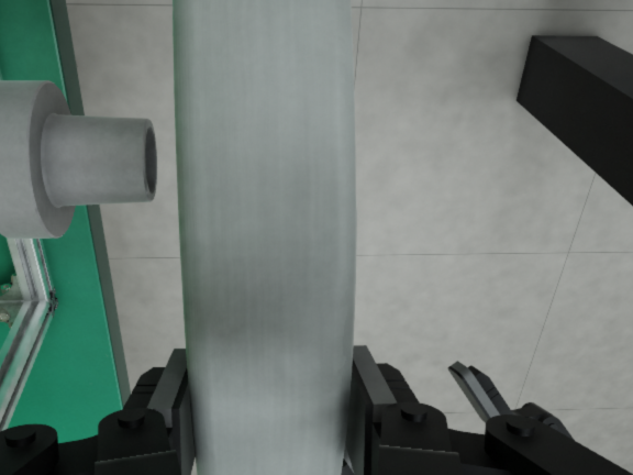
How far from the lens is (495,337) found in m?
1.73

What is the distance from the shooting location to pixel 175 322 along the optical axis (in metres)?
1.58

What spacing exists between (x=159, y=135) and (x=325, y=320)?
1.25m

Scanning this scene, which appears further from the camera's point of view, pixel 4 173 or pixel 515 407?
pixel 515 407

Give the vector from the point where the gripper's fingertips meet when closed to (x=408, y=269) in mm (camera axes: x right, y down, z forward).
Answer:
(249, 45, 1413)

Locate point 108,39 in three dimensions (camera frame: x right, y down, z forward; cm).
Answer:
(-41.8, -39.8, 117.4)

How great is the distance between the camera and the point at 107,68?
1.21 m

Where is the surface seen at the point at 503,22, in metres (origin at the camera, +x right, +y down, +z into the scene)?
(0.383, -0.440, 1.245)

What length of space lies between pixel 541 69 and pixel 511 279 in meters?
0.60

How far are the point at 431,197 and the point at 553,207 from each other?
312 mm

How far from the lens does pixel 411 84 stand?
50.95 inches

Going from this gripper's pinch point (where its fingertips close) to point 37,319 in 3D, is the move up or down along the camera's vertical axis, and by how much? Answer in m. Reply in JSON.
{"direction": "down", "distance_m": 0.026}

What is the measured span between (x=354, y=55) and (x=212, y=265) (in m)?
1.20

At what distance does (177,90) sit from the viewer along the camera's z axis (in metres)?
0.11

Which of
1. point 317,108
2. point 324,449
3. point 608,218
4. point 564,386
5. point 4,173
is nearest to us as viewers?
point 317,108

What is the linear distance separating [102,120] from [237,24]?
154 millimetres

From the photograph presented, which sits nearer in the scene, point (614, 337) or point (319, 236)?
point (319, 236)

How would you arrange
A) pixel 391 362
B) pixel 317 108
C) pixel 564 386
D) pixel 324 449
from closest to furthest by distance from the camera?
pixel 317 108, pixel 324 449, pixel 391 362, pixel 564 386

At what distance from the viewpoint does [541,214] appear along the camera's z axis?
1514 mm

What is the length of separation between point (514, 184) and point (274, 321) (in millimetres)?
1430

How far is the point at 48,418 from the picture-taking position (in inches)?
23.12

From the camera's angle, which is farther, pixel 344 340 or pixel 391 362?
pixel 391 362

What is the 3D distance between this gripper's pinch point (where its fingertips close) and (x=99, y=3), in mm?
1176

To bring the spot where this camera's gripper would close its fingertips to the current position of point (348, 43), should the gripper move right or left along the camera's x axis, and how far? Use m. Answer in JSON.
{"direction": "right", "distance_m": 0.018}

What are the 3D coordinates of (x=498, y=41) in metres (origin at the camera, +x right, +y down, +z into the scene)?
(0.378, -0.409, 1.264)

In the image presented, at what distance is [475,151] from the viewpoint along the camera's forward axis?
1398mm

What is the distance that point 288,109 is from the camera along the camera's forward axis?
4.46 inches
